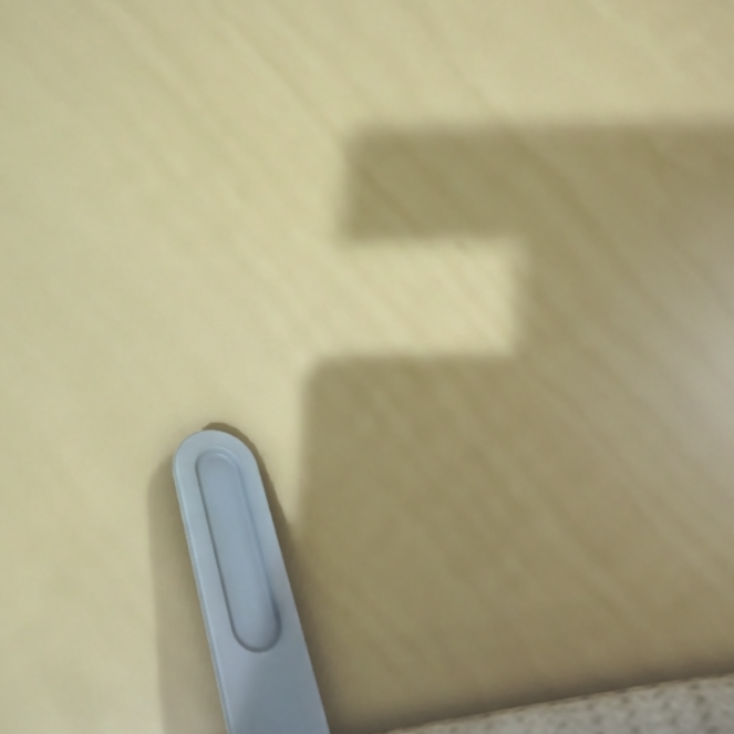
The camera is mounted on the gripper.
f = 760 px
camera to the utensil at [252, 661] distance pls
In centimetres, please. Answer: about 13.9cm
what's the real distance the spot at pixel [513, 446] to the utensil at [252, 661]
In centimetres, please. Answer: about 7.2cm
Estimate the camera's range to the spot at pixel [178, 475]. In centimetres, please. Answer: about 15.3cm
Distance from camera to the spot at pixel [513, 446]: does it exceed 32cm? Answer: no
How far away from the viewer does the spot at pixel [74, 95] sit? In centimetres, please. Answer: about 19.4cm
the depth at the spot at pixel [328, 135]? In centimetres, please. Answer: about 19.2cm
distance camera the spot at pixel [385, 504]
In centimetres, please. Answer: about 16.6cm
